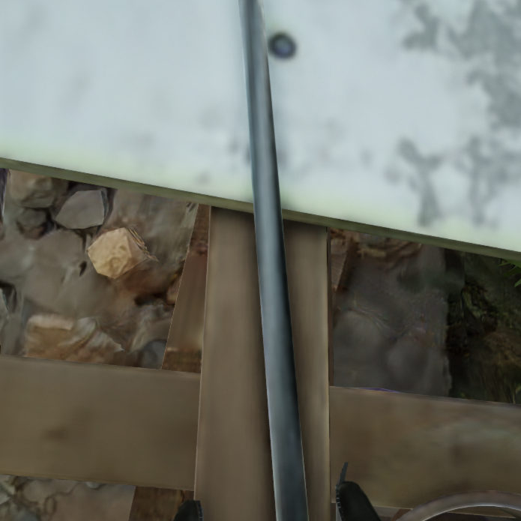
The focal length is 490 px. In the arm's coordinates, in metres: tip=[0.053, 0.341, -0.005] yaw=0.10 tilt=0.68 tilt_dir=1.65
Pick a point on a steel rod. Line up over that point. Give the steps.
Steel rod: pixel (292, 486)
Where the gripper would land: (269, 484)
Gap right in the picture ≈ 0.005 m
Gap up in the picture ≈ 0.002 m
Picture right, in the arm's axes = (cos(yaw), sin(yaw)) = (cos(0.10), sin(0.10)) = (0.995, 0.100)
Picture up, in the arm's axes = (-sin(yaw), cos(yaw)) = (-0.100, 0.995)
Move = gap right × picture right + gap up × picture up = 0.005 × (0.995, 0.100) + 0.002 × (-0.100, 0.995) = (0.005, 0.002) m
Goal = tip + move = (0.053, 0.341) + (0.005, 0.002) = (0.058, 0.343) m
Distance to move = √(0.005² + 0.002²) = 0.005 m
Lined up before the move (within 0.02 m)? 0.005 < 0.02, so yes
